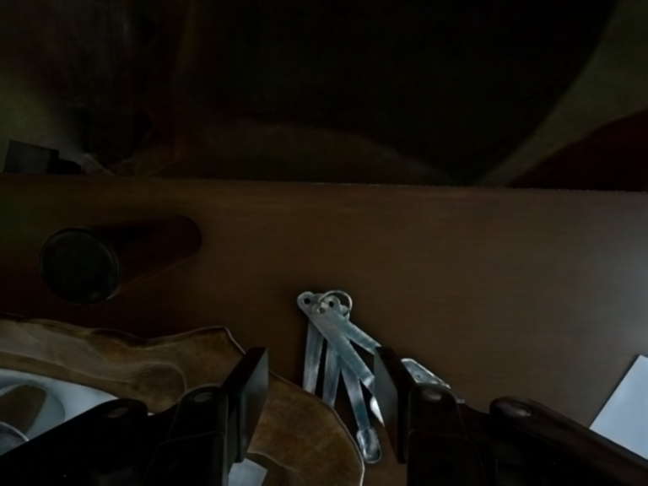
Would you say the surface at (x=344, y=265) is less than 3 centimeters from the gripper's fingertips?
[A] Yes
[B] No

B

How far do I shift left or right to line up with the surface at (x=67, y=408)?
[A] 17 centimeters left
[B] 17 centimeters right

A

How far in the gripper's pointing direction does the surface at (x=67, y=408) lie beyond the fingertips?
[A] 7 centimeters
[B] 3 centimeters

A

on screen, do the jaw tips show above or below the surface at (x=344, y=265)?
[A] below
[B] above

A

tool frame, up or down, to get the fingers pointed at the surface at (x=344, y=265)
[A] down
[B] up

B

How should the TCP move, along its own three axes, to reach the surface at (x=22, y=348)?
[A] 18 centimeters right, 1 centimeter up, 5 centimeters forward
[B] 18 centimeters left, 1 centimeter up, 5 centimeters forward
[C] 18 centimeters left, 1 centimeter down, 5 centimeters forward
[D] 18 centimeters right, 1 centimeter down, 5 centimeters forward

C

